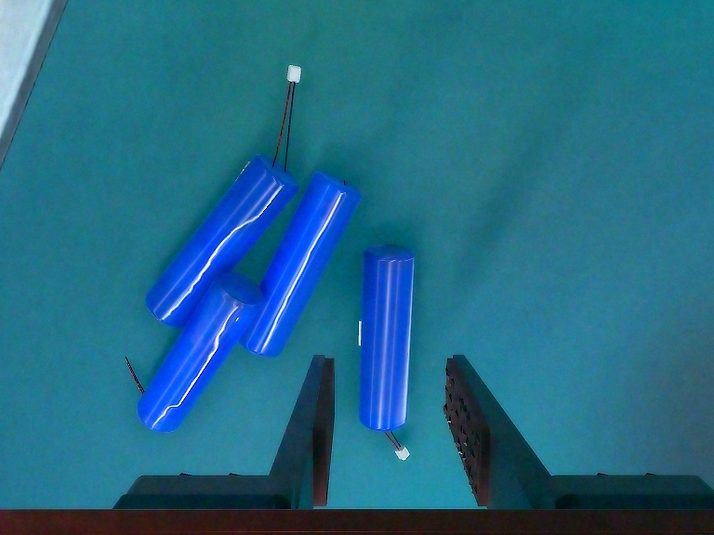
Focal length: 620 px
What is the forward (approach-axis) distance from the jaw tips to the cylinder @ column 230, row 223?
1.7 cm
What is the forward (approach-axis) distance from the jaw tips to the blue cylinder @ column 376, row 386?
2.6 cm
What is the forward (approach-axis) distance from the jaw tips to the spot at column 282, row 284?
2.1 cm
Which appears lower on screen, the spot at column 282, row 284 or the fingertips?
the fingertips
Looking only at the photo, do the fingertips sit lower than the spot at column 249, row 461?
no
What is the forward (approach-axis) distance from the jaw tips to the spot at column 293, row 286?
2.1 cm
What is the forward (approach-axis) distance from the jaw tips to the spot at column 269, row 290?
2.3 cm
